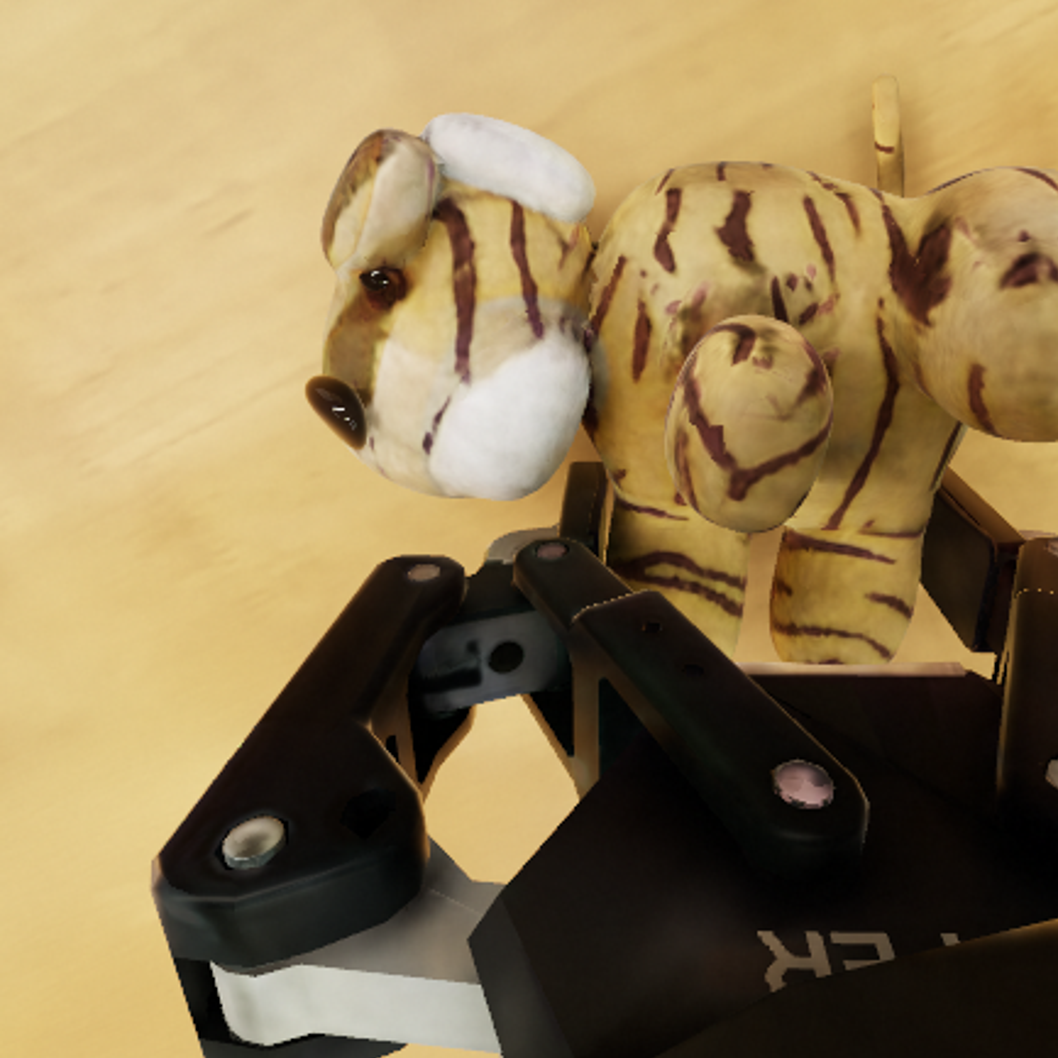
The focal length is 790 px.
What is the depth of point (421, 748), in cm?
11.3
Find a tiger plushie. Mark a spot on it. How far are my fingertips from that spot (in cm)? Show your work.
Where the fingertips would meet: pixel (750, 493), depth ≈ 17.2 cm
Tiger plushie: pixel (822, 389), depth ≈ 9.3 cm
Forward = object depth - fingertip depth = 9.3 - 17.2 = -7.9 cm
Right of the fingertips ≈ -0.4 cm
Down from the fingertips ≈ -1.5 cm
Total distance = √(forward² + right² + down²) = √((-7.9)² + (-0.4)² + (-1.5)²) = 8.1 cm
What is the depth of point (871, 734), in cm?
8.8
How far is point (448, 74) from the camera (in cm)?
17.2
